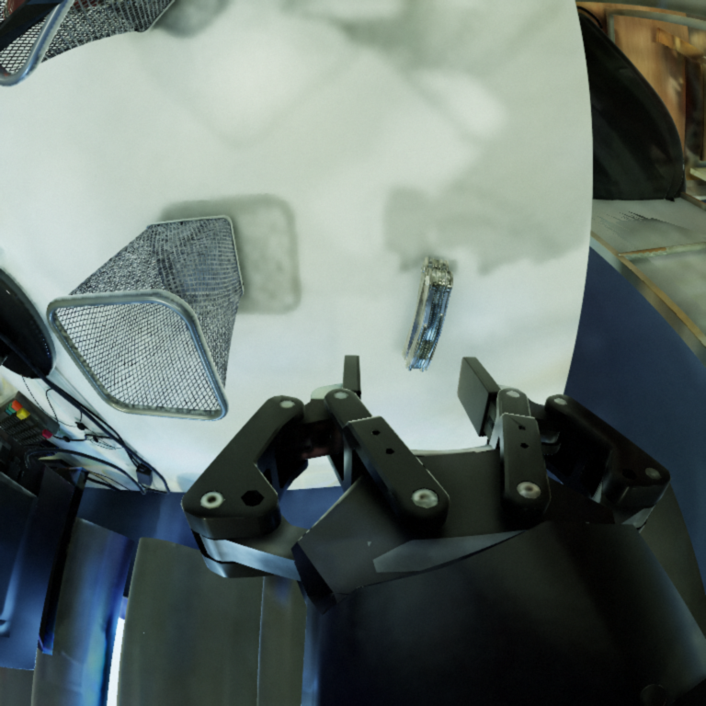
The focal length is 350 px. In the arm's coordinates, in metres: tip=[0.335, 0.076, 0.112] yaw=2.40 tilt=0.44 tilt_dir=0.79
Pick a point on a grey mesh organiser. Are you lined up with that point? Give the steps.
Grey mesh organiser: at (143, 26)
Spot straight below the gripper: (394, 257)
Gap right in the picture ≈ -0.147 m
Gap up in the picture ≈ 0.173 m
Picture right, in the arm's axes = (cos(yaw), sin(yaw)) = (cos(2.40), sin(2.40)) = (-0.737, 0.675)
Picture up, in the arm's axes = (-sin(yaw), cos(yaw)) = (-0.675, -0.737)
Move = gap right × picture right + gap up × picture up = -0.147 × (-0.737, 0.675) + 0.173 × (-0.675, -0.737) = (-0.008, -0.227) m
New position = tip + move = (0.335, 0.076) + (-0.008, -0.227) = (0.327, -0.151) m
Length of the move = √((-0.008)² + (-0.227)²) = 0.227 m
Lined up (within 0.02 m)? 0.227 ≥ 0.02, so no
